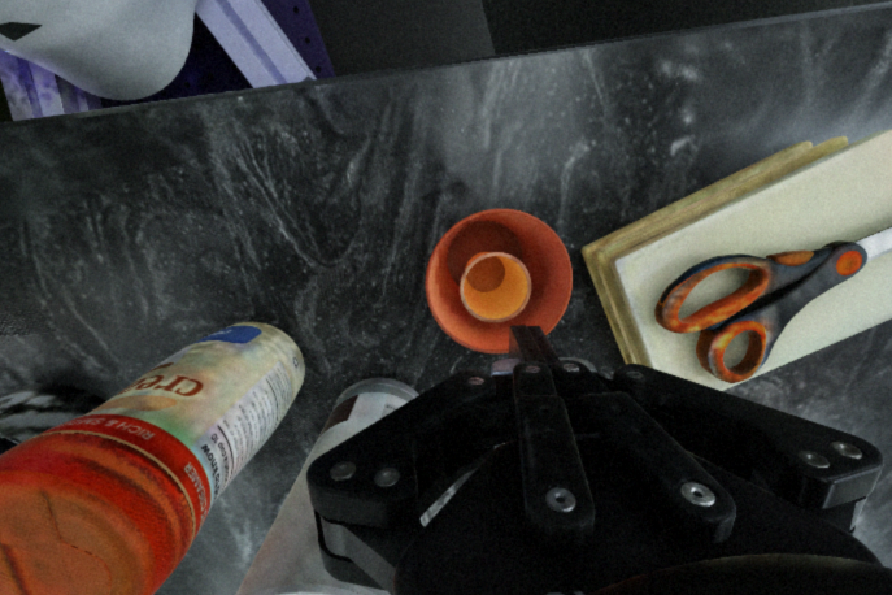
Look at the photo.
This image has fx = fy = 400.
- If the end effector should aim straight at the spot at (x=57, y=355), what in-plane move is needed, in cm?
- Centering the claw on the spot at (x=57, y=355) means moving it 31.6 centimeters left and 5.5 centimeters down.
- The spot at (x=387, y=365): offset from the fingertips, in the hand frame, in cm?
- Measured from the fingertips in the gripper frame, the spot at (x=387, y=365) lies 7.9 centimeters left, 6.8 centimeters down and 11.7 centimeters forward.
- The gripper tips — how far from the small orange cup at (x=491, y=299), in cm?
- The straight-line distance between the gripper tips and the small orange cup at (x=491, y=299) is 10.1 centimeters.
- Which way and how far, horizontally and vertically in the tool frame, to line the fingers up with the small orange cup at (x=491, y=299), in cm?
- The alignment correction needed for the small orange cup at (x=491, y=299) in the gripper frame is 0.3 centimeters left and 1.1 centimeters down.
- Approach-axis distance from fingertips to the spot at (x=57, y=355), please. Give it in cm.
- In the pointing direction, the distance still to close between the jaws and the spot at (x=57, y=355) is 11.8 centimeters.
